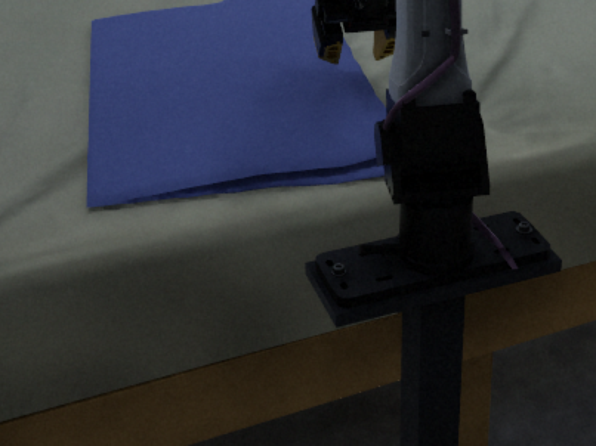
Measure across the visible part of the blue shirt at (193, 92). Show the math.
Real size ≈ 31.2 cm
Endpoints: (88, 102), (365, 76)
Size in the image = √((365 − 88)² + (102 − 76)²) = 278 px
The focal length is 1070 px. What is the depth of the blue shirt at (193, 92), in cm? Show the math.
Depth = focal length × real size ÷ size in the image = 1070 × 31.2 ÷ 278 = 120.1 cm
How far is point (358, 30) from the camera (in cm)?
117.2
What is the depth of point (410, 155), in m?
0.868
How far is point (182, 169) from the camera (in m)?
1.054
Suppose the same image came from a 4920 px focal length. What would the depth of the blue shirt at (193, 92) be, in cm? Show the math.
Depth = focal length × real size ÷ size in the image = 4920 × 31.2 ÷ 278 = 552.2 cm
